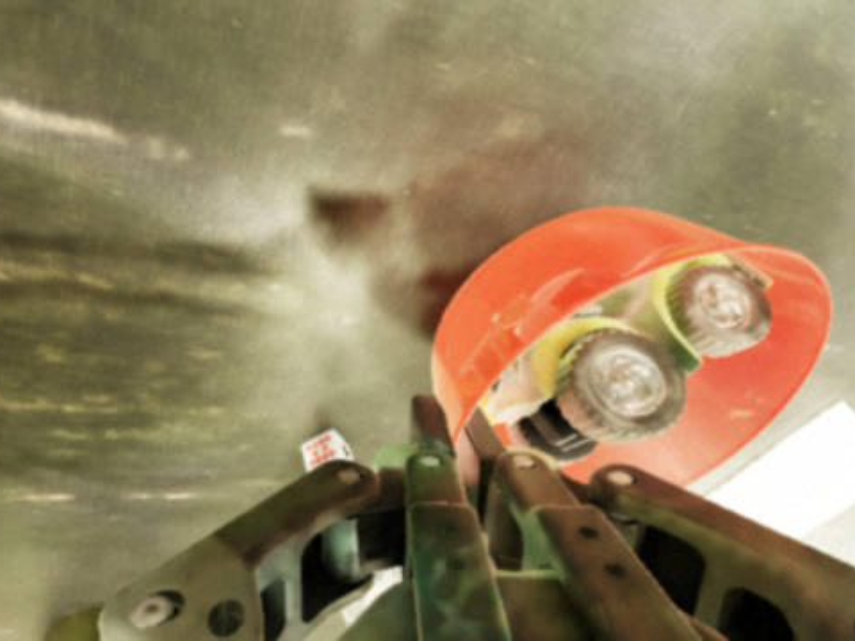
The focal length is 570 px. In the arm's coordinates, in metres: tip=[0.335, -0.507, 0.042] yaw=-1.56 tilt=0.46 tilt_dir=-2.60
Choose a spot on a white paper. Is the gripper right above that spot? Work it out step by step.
White paper: at (766, 486)
Spot straight below the gripper: (390, 320)
Error right in the image ≈ 0.271 m
Error up in the image ≈ -0.180 m
Image right, in the arm's axes = (cos(yaw), sin(yaw)) = (cos(-1.56), sin(-1.56)) = (0.011, -1.000)
Image up, in the arm's axes = (-sin(yaw), cos(yaw)) = (1.000, 0.011)
Move = error right × image right + error up × image up = 0.271 × (0.011, -1.000) + (-0.180) × (1.000, 0.011) = (-0.177, -0.273) m
Goal = tip + move = (0.335, -0.507) + (-0.177, -0.273) = (0.158, -0.780) m
Distance to move = √((-0.177)² + (-0.273)²) = 0.325 m
Lined up (within 0.02 m)? 0.325 ≥ 0.02, so no
